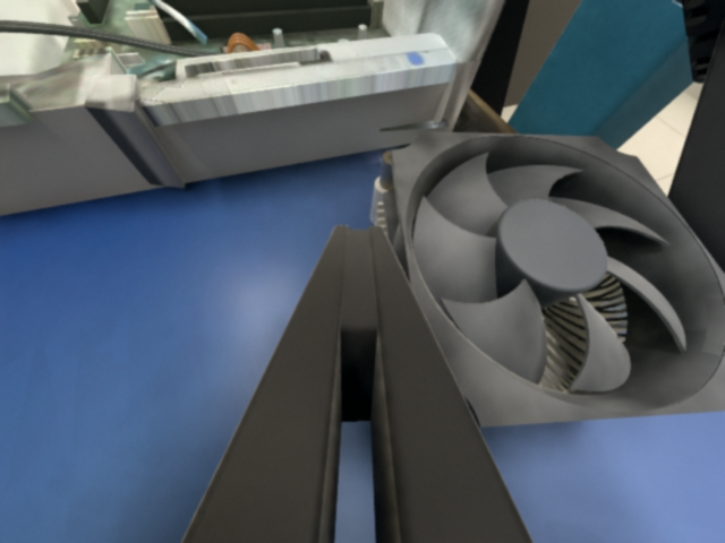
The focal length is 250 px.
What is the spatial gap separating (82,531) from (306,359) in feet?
0.352

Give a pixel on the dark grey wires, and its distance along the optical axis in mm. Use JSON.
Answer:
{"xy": [49, 29], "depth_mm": 104}

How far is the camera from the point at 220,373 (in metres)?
0.091

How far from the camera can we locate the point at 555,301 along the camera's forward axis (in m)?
0.066

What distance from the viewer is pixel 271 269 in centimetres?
11.0

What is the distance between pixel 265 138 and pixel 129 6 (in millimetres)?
179

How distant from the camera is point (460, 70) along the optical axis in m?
0.121

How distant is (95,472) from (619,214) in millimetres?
181

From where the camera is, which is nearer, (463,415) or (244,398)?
(463,415)

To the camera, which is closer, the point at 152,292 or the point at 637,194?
the point at 637,194

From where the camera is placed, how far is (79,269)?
4.10 inches

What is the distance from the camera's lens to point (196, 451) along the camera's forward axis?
80 mm

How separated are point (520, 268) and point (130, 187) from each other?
165 mm

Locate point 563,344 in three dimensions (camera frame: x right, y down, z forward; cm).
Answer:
(6.0, 2.2, 7.5)

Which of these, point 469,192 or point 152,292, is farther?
point 152,292

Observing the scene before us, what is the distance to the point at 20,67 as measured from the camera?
126mm

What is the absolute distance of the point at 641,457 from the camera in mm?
88

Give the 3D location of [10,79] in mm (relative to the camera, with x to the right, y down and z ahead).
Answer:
(-151, -83, 107)
